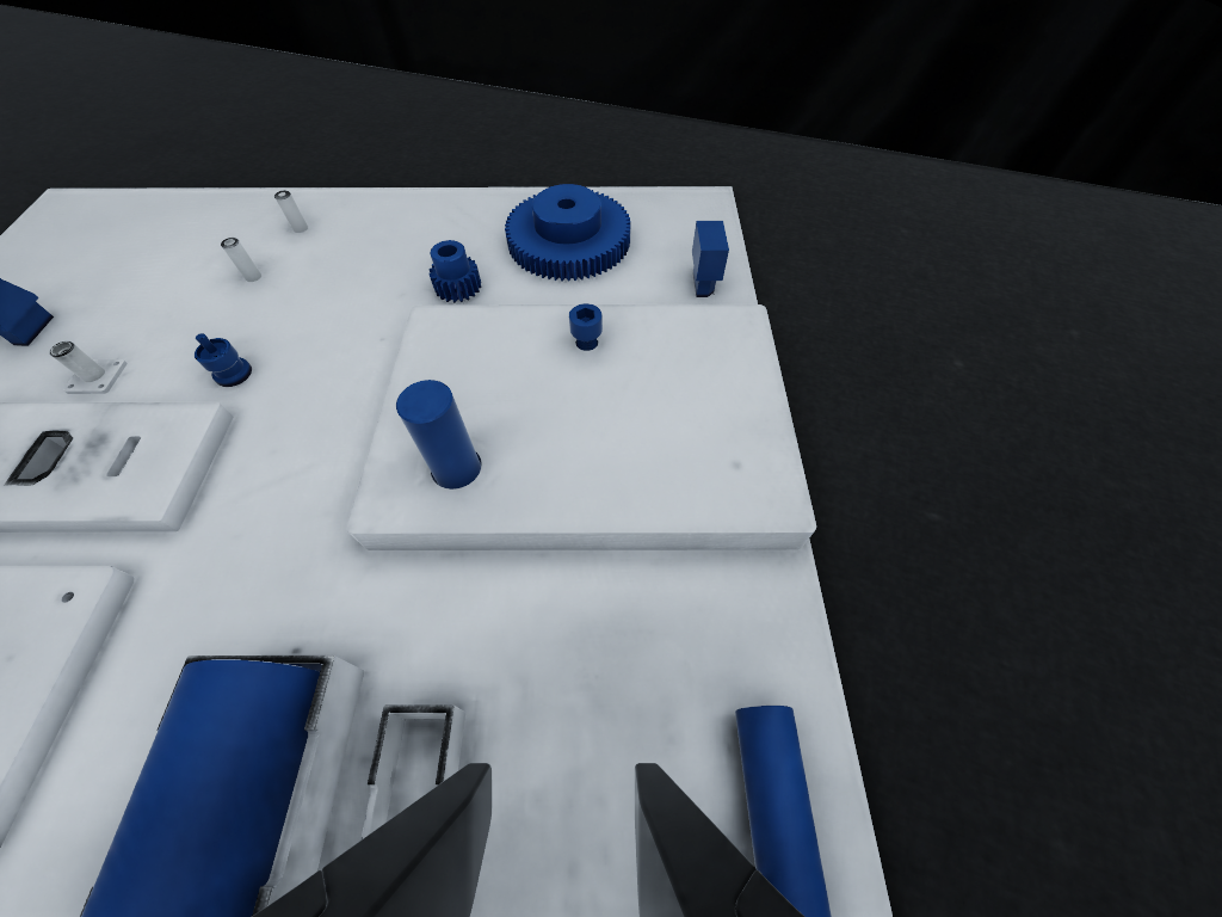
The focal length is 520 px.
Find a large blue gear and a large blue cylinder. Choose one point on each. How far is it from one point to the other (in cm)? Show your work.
Large blue gear: pixel (588, 231), depth ~ 25.0 cm
Large blue cylinder: pixel (218, 727), depth ~ 11.9 cm
Gap in the image plane ~ 18.7 cm
Depth gap = 25.0 - 11.9 = 13.1 cm
Straight-line distance = sqrt(gap in the image plane**2 + depth gap**2) = sqrt(18.7**2 + 13.1**2) = 22.8 cm
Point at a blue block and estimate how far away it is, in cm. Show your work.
Pixel: (713, 247)
Edge pixels: (710, 221), (710, 294)
Size in the image = 294 - 221 = 73 px
Physical size ~ 3.1 cm
Depth = focal length * physical size / size in the image = 520 * 3.1 / 73 = 22.1 cm
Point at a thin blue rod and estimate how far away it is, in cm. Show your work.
Pixel: (765, 751)
Edge pixels: (749, 819), (811, 807)
Size in the image = sqrt((811 - 749)**2 + (819 - 807)**2) = 63 px
Physical size ~ 1.5 cm
Depth = focal length * physical size / size in the image = 520 * 1.5 / 63 = 12.4 cm
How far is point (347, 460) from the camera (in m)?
0.197
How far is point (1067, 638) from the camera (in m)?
0.168
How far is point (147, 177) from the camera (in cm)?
31.3
